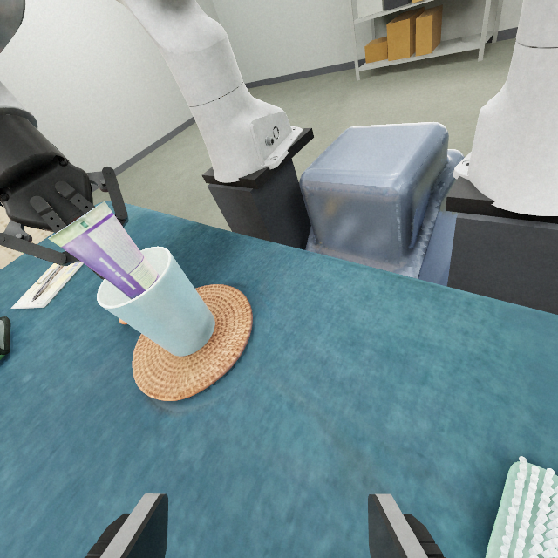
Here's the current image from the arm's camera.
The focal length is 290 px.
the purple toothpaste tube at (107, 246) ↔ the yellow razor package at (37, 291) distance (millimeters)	398
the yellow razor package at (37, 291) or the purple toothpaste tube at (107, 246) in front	purple toothpaste tube
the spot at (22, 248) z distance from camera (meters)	0.281
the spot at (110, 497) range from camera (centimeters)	25.2
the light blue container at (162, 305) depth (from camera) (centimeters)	26.6
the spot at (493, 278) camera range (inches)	14.9
